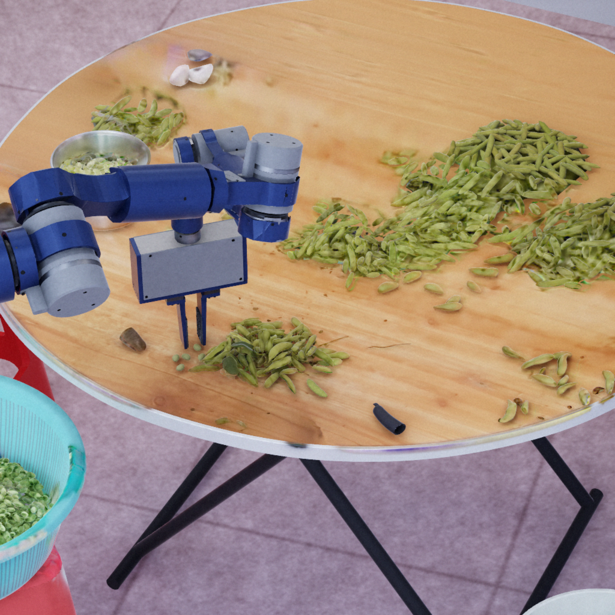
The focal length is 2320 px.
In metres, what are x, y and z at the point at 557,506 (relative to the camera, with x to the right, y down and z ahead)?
(0.440, 0.350, 4.080)

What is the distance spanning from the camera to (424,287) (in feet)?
11.035

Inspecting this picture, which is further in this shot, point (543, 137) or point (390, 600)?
point (390, 600)

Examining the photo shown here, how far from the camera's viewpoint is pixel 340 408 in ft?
10.366

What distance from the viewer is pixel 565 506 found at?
4080 mm

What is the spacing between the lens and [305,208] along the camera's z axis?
352.6 centimetres

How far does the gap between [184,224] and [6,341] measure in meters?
1.219

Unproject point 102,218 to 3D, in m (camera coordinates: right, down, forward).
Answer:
(-0.306, -0.132, 3.466)

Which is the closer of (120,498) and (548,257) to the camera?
(548,257)

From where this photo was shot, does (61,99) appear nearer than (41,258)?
No

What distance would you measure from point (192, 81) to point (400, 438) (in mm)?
930

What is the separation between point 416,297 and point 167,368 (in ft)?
1.266

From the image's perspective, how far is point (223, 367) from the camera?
320.1 centimetres

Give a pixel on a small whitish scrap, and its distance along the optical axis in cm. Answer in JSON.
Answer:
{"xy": [181, 76], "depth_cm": 378.2}

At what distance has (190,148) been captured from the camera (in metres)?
3.049

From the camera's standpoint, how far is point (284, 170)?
9.118ft

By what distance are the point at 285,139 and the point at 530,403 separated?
0.593 metres

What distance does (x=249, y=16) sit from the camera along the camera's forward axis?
156.27 inches
